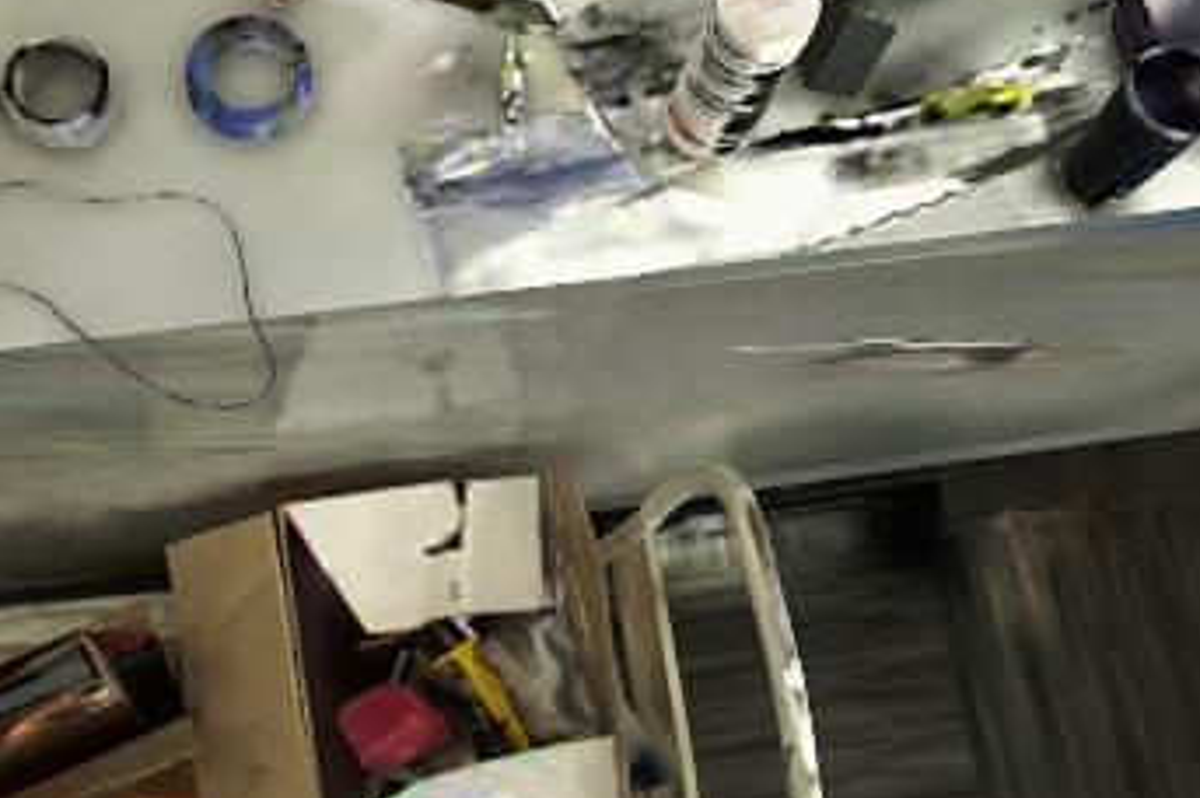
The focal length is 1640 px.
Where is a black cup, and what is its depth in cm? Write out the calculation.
Pixel: (1142, 120)
Endpoints: (1109, 96), (1173, 160)
Span in the image = sqrt((1173 - 1109)**2 + (160 - 96)**2) = 91 px
Real span ~ 7.5 cm
Distance = focal length * real span / span in the image = 1640 * 7.5 / 91 = 135.2 cm
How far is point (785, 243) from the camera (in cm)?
146.6
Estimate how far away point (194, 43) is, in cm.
146.1
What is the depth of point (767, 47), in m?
1.301
